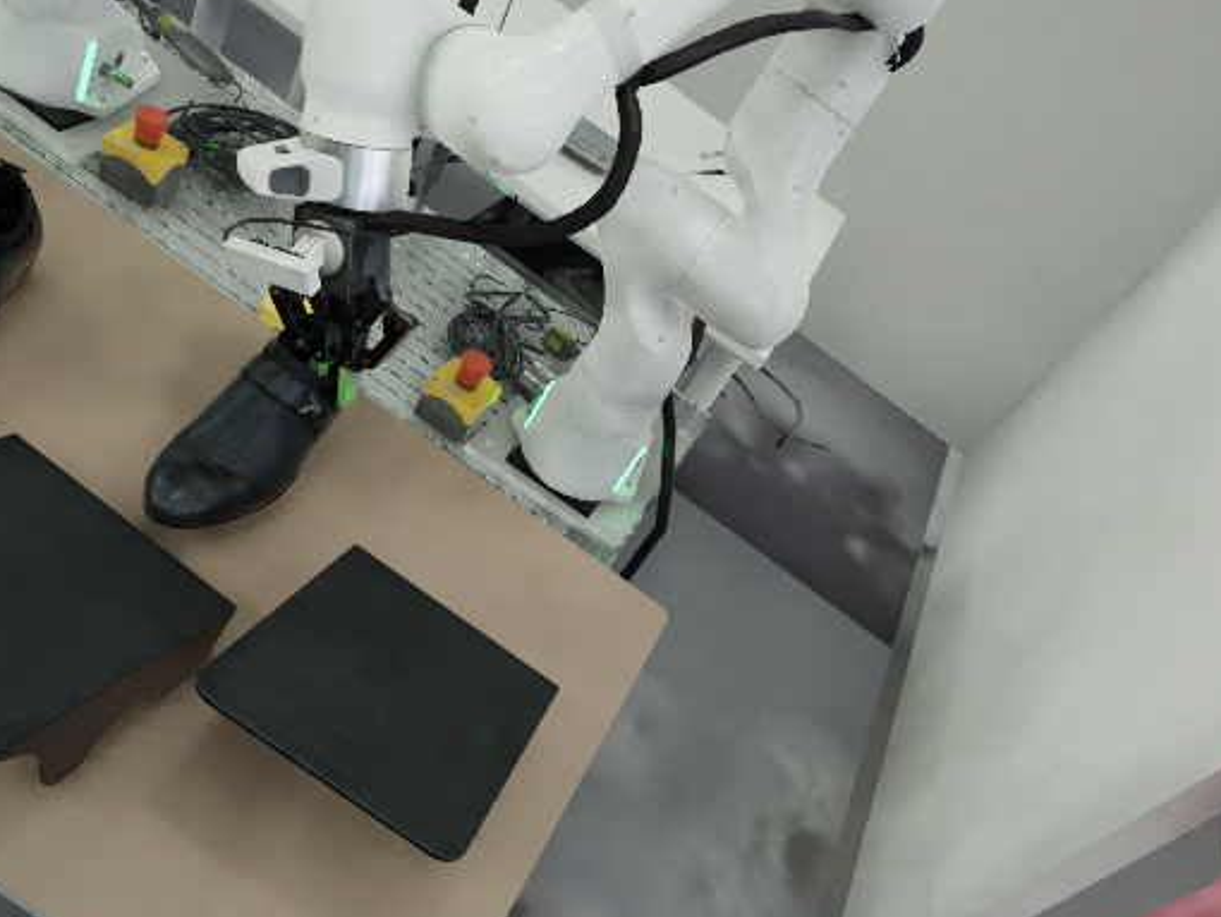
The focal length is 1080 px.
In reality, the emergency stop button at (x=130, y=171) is 9.6cm wide.
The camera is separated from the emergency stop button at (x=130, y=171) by 131.9cm.
